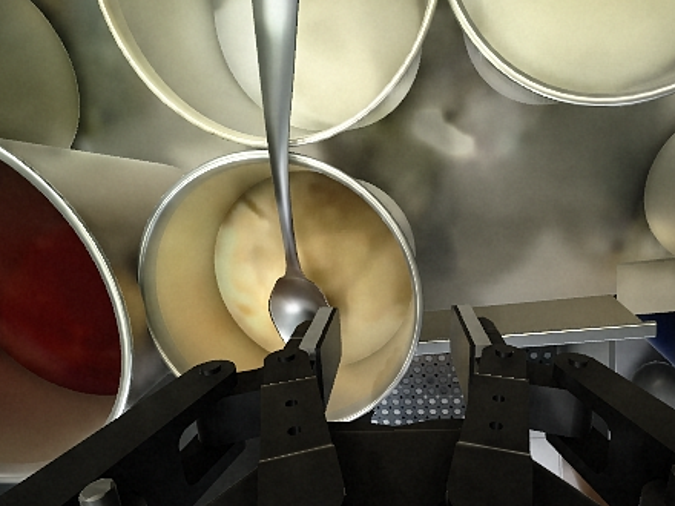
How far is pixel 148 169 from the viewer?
257 mm

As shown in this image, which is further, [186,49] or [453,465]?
[186,49]

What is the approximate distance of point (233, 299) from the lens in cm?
23.5

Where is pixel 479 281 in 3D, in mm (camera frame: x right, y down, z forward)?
(101, 20, 266)

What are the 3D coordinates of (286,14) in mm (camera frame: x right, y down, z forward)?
(-14, -73, 134)

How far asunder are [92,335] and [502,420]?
24.8cm

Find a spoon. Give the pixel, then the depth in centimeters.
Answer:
(278, 43), 13.8 centimeters

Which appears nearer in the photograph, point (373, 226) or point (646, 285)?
point (373, 226)

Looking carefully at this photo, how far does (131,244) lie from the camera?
7.58 inches

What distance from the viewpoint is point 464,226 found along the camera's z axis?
0.26m

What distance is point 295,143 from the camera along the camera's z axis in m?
0.16

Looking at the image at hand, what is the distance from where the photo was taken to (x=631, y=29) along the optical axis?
138 millimetres

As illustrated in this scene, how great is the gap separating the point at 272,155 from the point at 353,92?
0.07m

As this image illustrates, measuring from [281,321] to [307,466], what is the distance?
0.534 ft

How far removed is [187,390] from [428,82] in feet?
0.73

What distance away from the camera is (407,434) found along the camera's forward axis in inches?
3.04

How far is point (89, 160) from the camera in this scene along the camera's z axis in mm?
221
